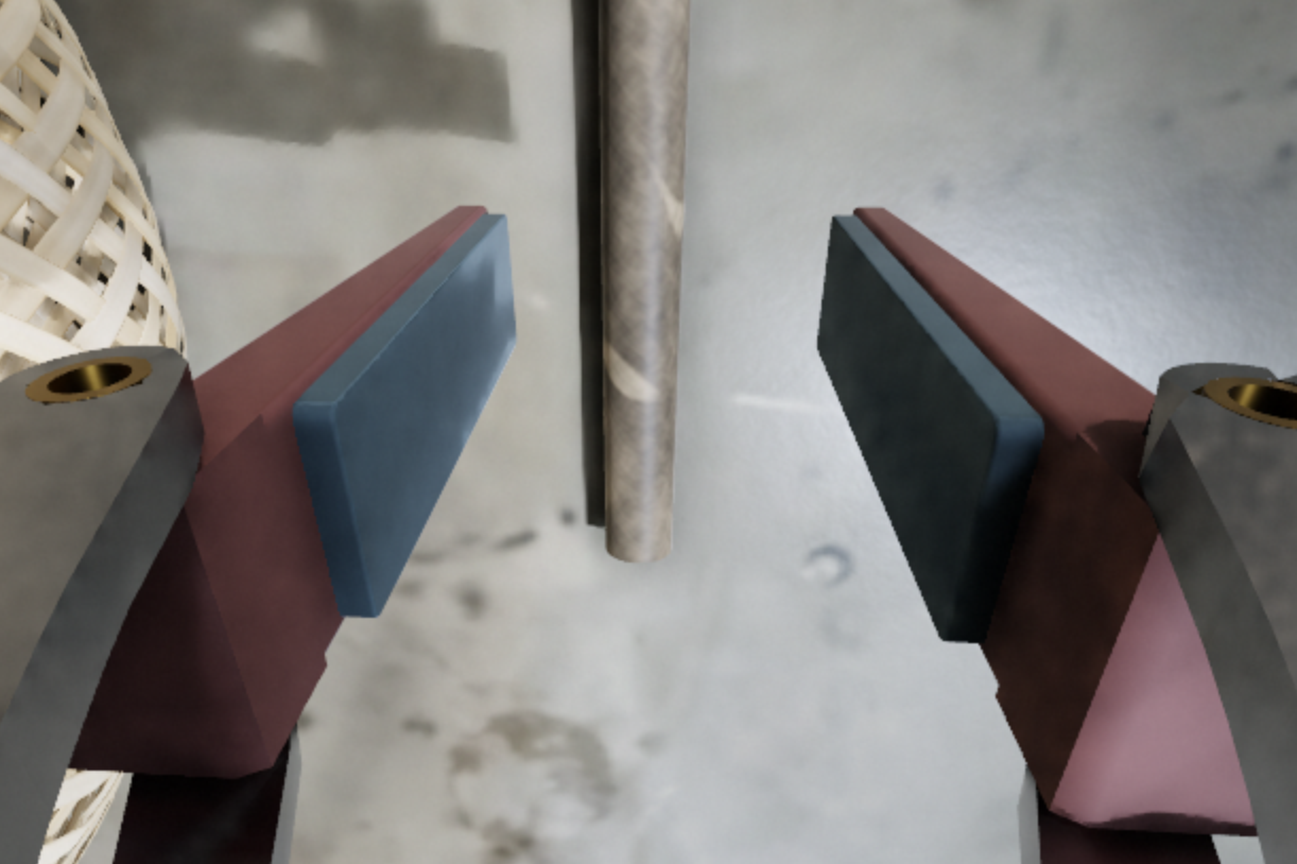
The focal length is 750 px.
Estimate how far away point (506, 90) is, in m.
0.207
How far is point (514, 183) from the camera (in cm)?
21.4
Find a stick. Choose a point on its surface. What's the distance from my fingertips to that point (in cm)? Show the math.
Where the fingertips would meet: pixel (666, 279), depth ~ 10.7 cm
Stick: pixel (650, 342), depth ~ 20.5 cm
Ahead = object depth - fingertip depth = 20.5 - 10.7 = 9.8 cm
Right of the fingertips ~ 0.2 cm
Down from the fingertips ~ 0.0 cm
Straight-line distance = sqrt(ahead**2 + right**2 + down**2) = sqrt(9.8**2 + 0.2**2 + 0.0**2) = 9.8 cm
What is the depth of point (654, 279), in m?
0.200
